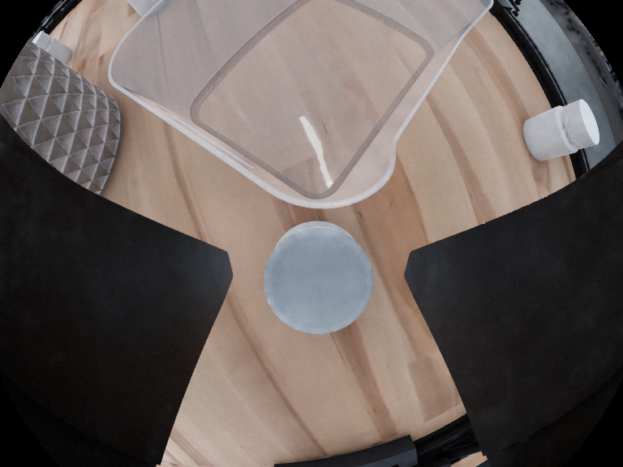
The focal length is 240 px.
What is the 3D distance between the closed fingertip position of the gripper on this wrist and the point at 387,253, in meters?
0.081

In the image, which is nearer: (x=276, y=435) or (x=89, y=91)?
(x=89, y=91)

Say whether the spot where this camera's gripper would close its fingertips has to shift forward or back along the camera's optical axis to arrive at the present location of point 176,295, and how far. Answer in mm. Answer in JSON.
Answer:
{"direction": "back", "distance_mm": 36}

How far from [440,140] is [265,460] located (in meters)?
0.332

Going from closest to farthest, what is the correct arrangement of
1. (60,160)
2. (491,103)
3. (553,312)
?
(553,312) < (60,160) < (491,103)

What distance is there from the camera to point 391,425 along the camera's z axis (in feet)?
0.516

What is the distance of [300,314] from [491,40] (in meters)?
0.312

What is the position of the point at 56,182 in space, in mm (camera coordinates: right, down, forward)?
(-32, -6, 17)

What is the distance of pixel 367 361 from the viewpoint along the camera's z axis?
0.153 m

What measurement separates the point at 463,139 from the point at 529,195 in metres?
0.088

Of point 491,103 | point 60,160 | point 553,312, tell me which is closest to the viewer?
point 553,312

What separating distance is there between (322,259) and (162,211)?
0.134 metres

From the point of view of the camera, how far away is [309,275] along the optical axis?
3.06 inches

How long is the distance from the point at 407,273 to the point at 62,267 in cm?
9.4

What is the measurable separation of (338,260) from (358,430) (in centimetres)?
18.8

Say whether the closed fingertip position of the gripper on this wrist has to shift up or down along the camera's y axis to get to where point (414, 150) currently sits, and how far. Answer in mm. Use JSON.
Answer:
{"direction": "up", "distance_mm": 68}

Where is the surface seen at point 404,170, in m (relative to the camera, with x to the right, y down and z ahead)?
(0.062, -0.042, 0.147)

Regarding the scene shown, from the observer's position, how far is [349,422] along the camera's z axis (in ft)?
0.514

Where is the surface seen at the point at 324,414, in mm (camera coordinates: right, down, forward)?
(10, 150, 156)

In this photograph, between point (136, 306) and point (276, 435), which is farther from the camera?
point (276, 435)

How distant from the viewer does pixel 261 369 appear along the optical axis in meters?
0.154

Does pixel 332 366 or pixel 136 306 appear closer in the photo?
pixel 136 306

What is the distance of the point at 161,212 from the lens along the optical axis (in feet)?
0.486

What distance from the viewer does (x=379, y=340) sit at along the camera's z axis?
152 mm

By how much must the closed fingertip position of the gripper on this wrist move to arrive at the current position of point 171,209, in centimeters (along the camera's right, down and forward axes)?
(-10.3, -2.8, 6.5)

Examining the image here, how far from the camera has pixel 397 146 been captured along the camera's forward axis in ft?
0.478

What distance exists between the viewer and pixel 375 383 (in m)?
0.155
